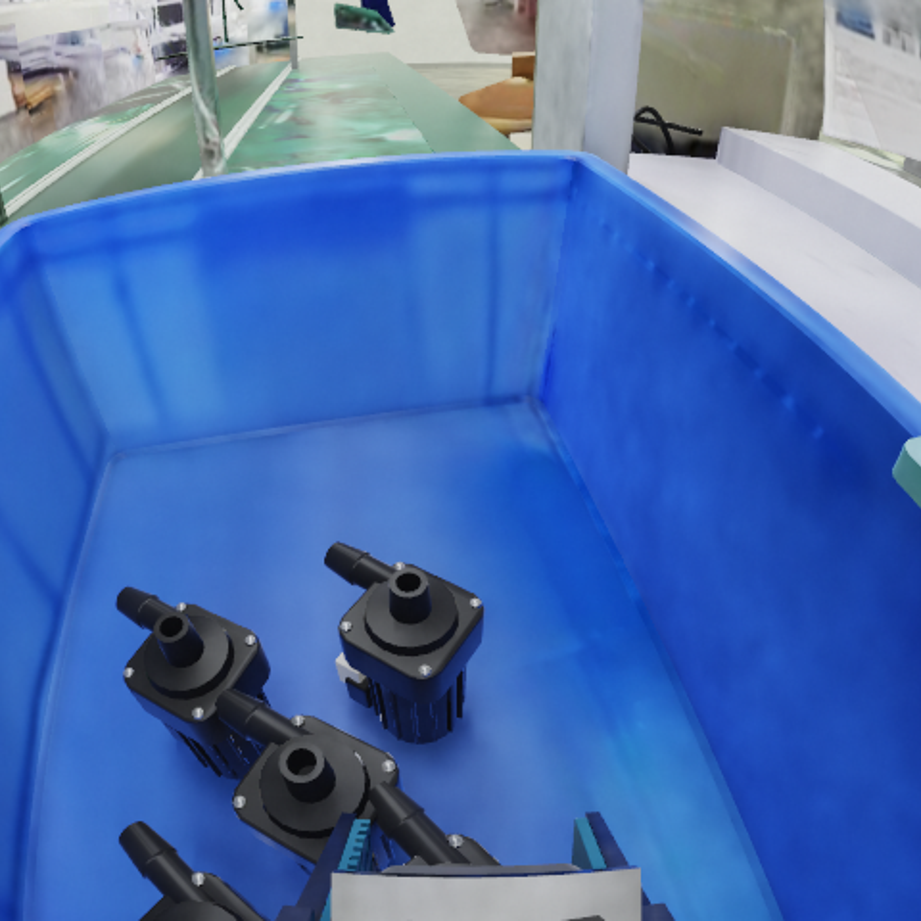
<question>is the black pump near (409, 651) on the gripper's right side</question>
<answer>No</answer>
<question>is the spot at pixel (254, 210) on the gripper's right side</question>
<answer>No</answer>
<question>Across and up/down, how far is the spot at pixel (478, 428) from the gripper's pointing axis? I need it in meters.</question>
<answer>0.008 right; 0.133 up</answer>
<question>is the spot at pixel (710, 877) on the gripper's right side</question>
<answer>Yes</answer>
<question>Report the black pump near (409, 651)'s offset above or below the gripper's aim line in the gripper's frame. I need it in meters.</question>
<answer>0.040 up</answer>
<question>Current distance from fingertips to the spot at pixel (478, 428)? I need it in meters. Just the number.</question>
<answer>0.283</answer>
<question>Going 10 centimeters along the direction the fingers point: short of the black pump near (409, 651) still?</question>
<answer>No</answer>
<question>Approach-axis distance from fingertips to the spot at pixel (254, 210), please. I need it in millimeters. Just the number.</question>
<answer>163</answer>
